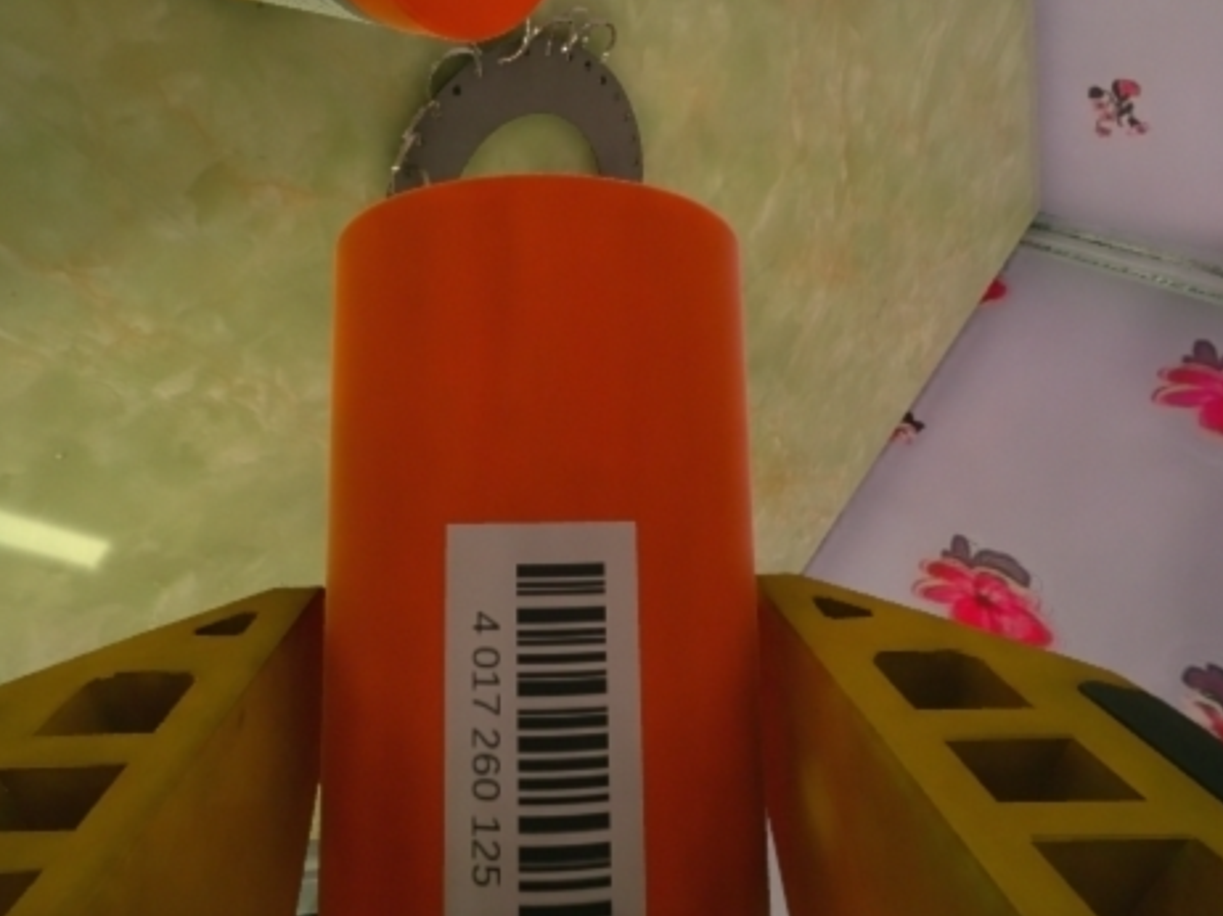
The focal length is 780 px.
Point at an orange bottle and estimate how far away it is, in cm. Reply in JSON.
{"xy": [581, 641], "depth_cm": 6.7}
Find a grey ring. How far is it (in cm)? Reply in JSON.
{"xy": [509, 88], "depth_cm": 29.2}
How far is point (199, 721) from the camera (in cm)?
6.3
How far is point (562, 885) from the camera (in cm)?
6.4
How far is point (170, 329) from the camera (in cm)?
25.0
